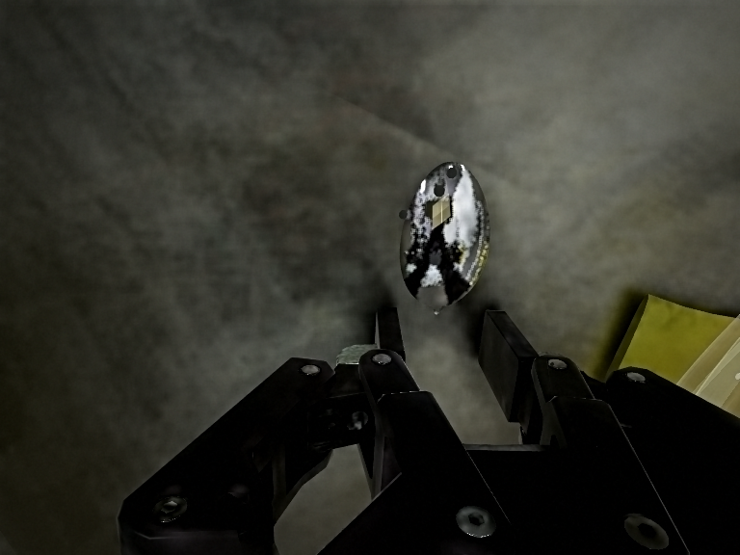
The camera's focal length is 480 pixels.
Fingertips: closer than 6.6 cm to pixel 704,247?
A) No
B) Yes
A)
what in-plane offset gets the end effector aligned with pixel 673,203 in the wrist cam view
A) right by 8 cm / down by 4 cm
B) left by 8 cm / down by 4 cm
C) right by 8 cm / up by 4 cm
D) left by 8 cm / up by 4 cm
C)
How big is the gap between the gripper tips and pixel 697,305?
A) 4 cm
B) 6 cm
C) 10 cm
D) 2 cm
C)
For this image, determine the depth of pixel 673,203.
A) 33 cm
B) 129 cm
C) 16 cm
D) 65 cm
C)
